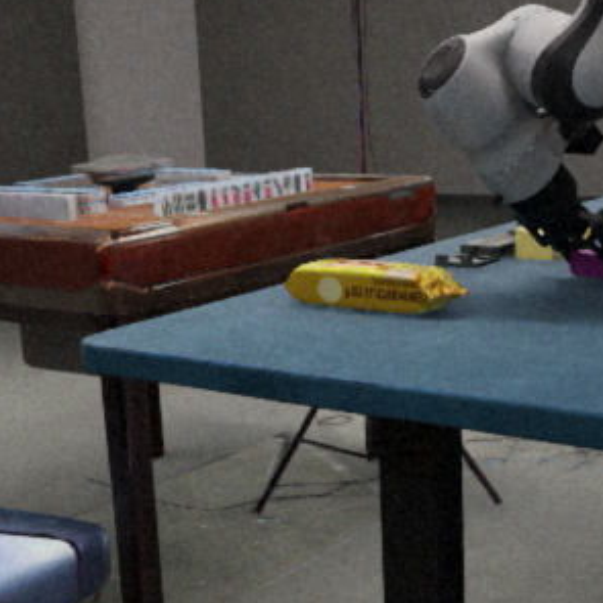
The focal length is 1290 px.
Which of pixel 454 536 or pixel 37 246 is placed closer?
pixel 454 536

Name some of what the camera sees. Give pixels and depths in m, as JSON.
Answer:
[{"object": "yellow snack package", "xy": [344, 285], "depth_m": 1.448}]

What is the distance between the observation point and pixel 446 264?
1706 mm

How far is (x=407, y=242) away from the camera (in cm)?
275.8

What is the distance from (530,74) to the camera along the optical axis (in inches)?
52.55

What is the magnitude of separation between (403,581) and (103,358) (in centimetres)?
38.2

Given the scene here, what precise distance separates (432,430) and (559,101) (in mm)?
357

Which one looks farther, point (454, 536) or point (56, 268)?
point (56, 268)

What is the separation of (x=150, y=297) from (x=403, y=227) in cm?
75.0

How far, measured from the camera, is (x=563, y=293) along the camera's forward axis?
148.4 cm

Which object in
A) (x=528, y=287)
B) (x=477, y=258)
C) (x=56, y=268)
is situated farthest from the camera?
(x=56, y=268)

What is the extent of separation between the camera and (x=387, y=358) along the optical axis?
1206 millimetres

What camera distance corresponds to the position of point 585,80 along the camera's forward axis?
1293 mm

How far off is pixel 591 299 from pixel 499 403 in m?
0.440

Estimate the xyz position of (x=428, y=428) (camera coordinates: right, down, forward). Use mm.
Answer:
(122, 122, 1233)

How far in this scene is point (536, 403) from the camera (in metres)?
1.024

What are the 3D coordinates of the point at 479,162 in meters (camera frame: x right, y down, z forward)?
(0.193, -0.149, 1.414)

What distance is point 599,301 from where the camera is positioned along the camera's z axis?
4.676 feet
